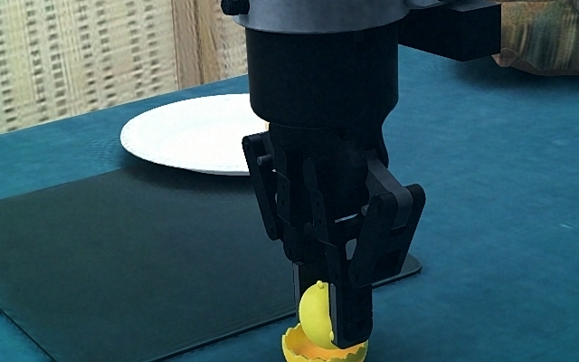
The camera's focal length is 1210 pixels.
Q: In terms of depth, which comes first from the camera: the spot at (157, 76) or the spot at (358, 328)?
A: spot at (358, 328)
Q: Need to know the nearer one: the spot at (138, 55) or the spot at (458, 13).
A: spot at (458, 13)
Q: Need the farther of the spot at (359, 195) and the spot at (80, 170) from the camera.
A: spot at (80, 170)
